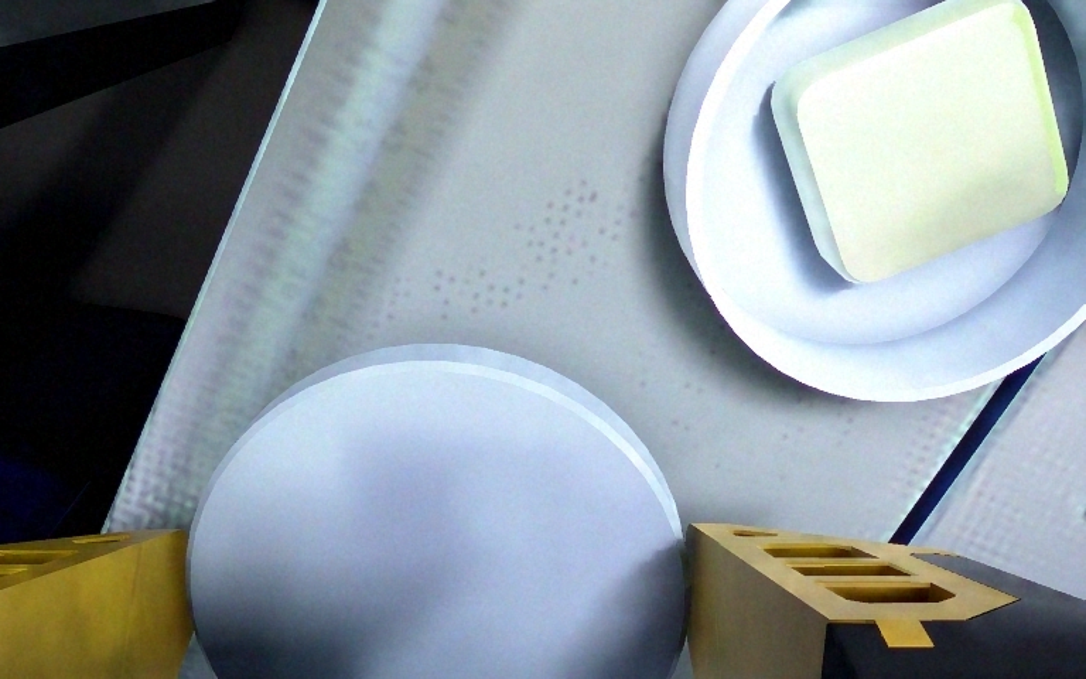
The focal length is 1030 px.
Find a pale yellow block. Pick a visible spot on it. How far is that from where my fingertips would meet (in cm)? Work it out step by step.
Where the fingertips would meet: at (442, 574), depth ≈ 14.4 cm
Pale yellow block: at (963, 164), depth ≈ 13.9 cm
Forward = object depth - fingertip depth = 13.9 - 14.4 = -0.5 cm
Right of the fingertips ≈ 7.1 cm
Down from the fingertips ≈ -5.7 cm
Total distance = sqrt(forward^2 + right^2 + down^2) = sqrt((-0.5)^2 + 7.1^2 + (-5.7)^2) = 9.1 cm
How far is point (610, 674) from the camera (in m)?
0.141
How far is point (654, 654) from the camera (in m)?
0.140
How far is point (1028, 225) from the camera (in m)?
0.158
